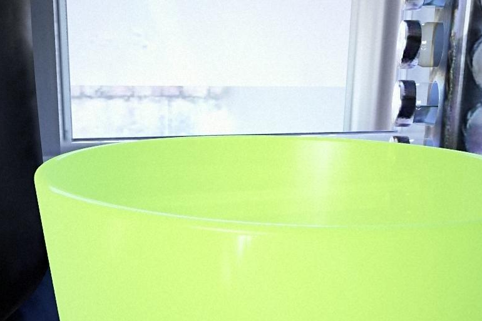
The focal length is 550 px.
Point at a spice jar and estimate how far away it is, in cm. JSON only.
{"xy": [437, 31], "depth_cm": 51.6}
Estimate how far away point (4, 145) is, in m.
0.367
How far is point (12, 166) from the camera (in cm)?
37.0
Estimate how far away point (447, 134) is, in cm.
50.5
